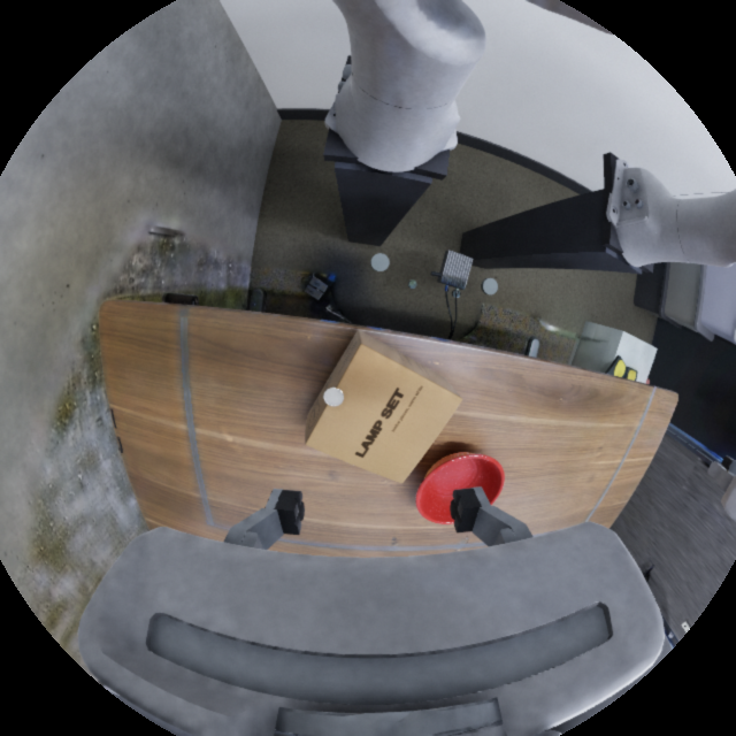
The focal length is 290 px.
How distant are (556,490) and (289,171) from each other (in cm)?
150.1

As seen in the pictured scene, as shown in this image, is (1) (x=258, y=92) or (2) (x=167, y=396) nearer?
(2) (x=167, y=396)

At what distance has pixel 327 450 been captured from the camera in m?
0.362

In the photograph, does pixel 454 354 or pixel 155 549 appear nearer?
pixel 155 549

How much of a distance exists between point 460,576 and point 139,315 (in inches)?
21.37

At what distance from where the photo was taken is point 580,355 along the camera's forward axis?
4.308 feet

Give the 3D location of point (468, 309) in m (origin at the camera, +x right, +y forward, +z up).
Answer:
(0.472, 1.266, 0.272)

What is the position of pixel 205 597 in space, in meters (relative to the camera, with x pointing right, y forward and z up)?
(-0.051, 0.059, -0.072)

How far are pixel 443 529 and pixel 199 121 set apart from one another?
1174 mm

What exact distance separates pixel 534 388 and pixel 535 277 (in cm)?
107.2

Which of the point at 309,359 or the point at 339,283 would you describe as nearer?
the point at 309,359

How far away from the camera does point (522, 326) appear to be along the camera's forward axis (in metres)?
1.299

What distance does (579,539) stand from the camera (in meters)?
0.076

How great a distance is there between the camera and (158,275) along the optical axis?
0.541 meters

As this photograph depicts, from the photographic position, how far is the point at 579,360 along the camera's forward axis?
131.7cm

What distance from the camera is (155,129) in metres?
0.332

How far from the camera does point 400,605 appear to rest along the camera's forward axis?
64 mm
